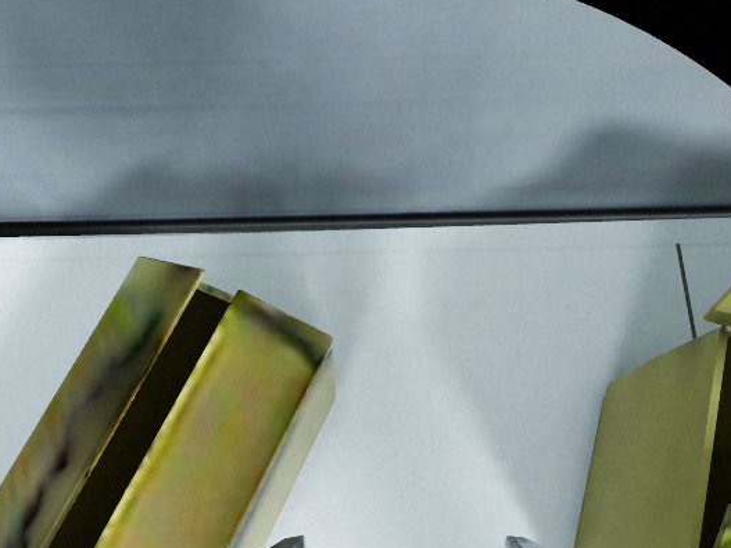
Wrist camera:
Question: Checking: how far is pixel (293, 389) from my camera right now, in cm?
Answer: 22.2 cm

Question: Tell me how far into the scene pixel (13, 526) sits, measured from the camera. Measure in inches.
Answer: 7.8 in

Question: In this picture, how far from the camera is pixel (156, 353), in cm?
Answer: 20.7 cm

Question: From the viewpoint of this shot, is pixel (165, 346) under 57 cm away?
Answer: Yep

